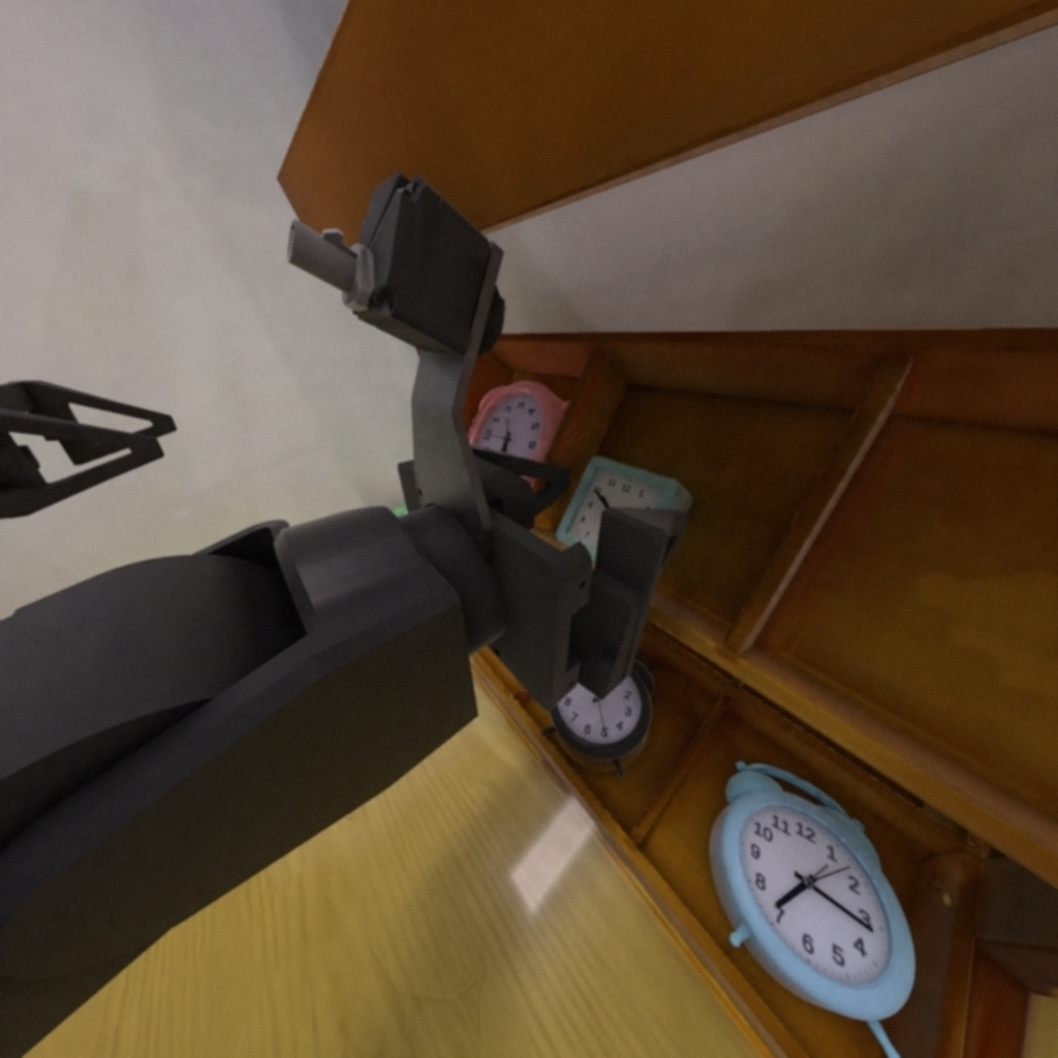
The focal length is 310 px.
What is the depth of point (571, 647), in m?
0.12
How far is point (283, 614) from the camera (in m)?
0.09
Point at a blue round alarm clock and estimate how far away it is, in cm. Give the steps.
Location: (821, 904)
Opposite edges: (767, 972), (872, 844)
Size in pixels = sqrt((872 - 767)^2 + (972 - 844)^2) = 166 px
Actual size ≈ 9.2 cm
Distance = focal length * actual size / size in pixels = 310 * 9.2 / 166 = 17.2 cm
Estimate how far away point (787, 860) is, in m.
0.19
